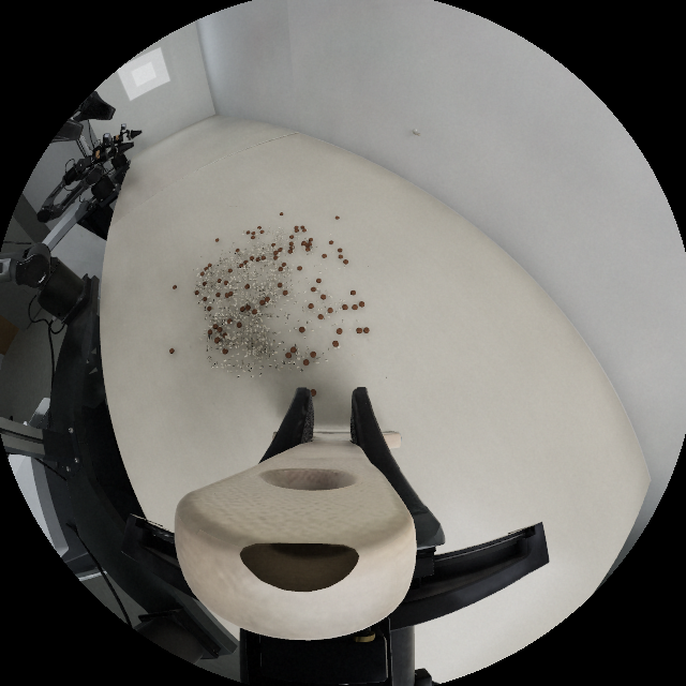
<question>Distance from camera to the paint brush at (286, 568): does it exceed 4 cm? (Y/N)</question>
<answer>N</answer>
